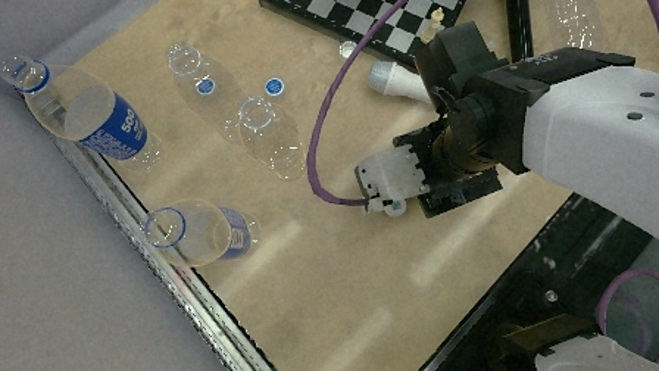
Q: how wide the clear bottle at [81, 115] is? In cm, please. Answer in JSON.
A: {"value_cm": 7.3}
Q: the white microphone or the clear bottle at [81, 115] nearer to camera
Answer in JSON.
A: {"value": "clear bottle"}
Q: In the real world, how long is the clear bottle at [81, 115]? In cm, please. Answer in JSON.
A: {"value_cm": 19.9}
